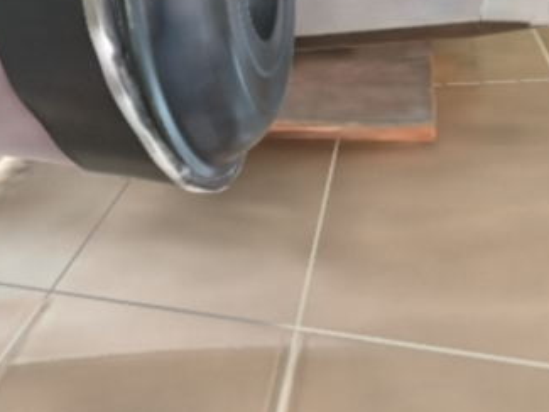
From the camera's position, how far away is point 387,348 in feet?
1.771

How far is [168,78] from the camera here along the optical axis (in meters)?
0.425

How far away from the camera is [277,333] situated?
56.1cm

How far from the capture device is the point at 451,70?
1.000 m

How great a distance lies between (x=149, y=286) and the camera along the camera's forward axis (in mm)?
628

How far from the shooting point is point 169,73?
423mm

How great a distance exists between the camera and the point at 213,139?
507 millimetres

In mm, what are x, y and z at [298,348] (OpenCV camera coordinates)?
(14, 140, 545)

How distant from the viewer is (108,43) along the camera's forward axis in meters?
0.379

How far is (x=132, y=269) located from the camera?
0.654 m

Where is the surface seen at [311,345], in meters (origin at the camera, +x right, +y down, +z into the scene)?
(0.027, 0.136, 0.547)

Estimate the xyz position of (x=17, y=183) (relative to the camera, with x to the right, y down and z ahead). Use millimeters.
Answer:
(-474, -42, 858)
